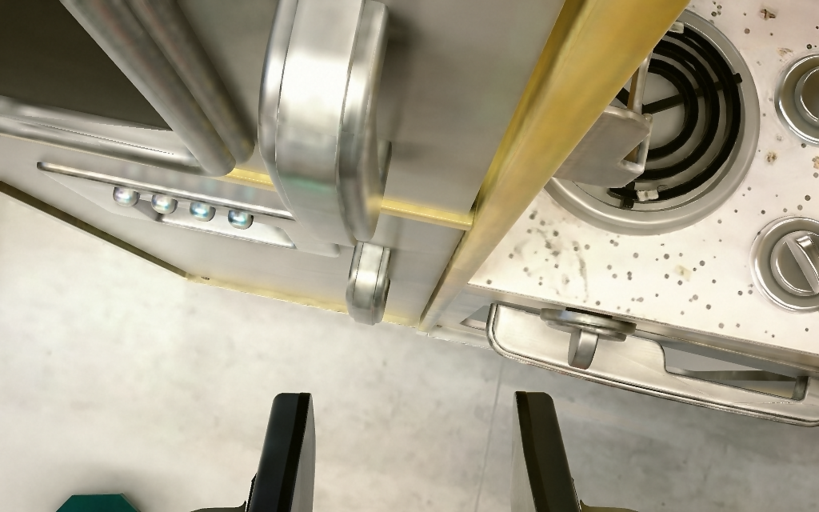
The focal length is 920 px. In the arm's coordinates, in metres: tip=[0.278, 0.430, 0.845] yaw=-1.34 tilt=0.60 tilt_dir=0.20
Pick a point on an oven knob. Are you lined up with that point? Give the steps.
Oven knob: pixel (580, 360)
Going straight down, the gripper lands at: (392, 383)
Gap right in the picture ≈ 0.107 m
Gap up in the picture ≈ 0.019 m
Picture right, in the arm's axes = (cos(yaw), sin(yaw)) = (cos(-1.34), sin(-1.34)) = (0.229, -0.973)
Picture up, in the arm's axes = (-sin(yaw), cos(yaw)) = (0.973, 0.229)
Move = gap right · picture right + gap up · picture up = 0.107 · (0.229, -0.973) + 0.019 · (0.973, 0.229) = (0.043, -0.100) m
Goal = tip + move = (0.278, 0.430) + (0.043, -0.100) = (0.321, 0.330) m
Length of the move = √(0.043² + (-0.100)²) = 0.109 m
Lined up (within 0.02 m)? 0.109 ≥ 0.02, so no
